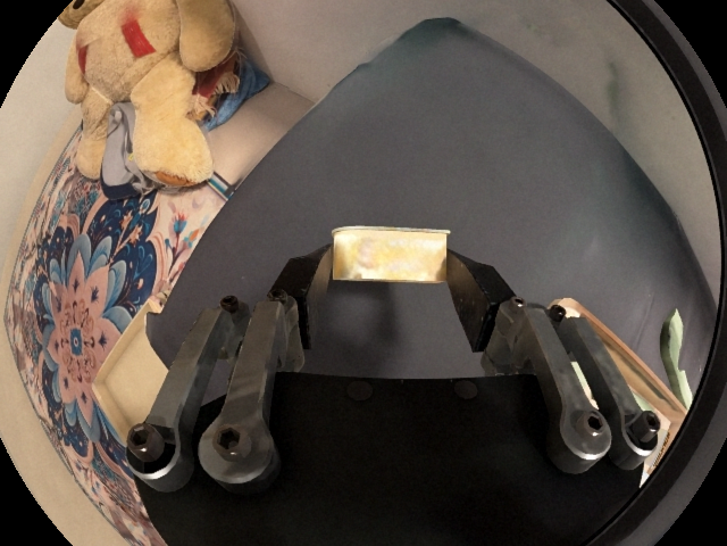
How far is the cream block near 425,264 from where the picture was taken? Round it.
The depth of the cream block near 425,264 is 12 centimeters.
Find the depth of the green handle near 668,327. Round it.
The distance from the camera to the green handle near 668,327 is 19 centimeters.
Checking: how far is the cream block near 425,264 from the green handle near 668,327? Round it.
From the cream block near 425,264 to the green handle near 668,327 it is 37 centimeters.
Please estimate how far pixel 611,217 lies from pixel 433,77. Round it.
distance from pixel 611,217 to pixel 433,77 is roughly 26 centimeters
